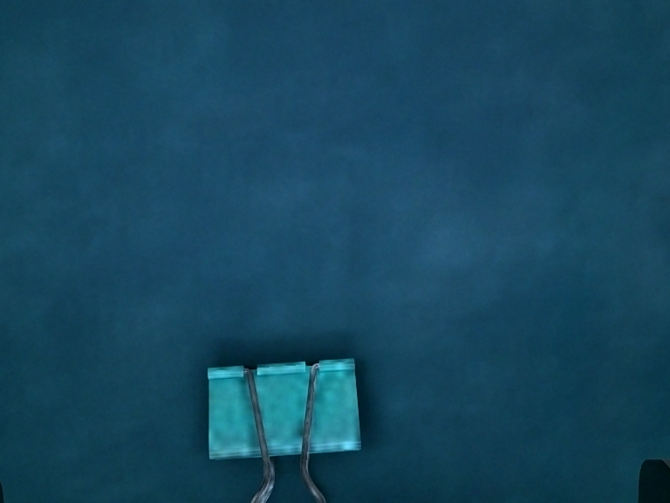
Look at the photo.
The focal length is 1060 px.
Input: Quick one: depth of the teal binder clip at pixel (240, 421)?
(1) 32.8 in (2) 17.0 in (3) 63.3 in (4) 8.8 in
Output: 4
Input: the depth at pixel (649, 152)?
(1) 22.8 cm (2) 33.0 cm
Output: 1
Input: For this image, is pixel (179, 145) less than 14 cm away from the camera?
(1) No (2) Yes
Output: 1
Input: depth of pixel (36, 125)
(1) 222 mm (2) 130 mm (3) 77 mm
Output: 1
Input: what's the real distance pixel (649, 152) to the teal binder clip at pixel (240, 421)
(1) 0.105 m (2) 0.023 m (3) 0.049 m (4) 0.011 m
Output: 1
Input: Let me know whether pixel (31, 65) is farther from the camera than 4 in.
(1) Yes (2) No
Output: 1
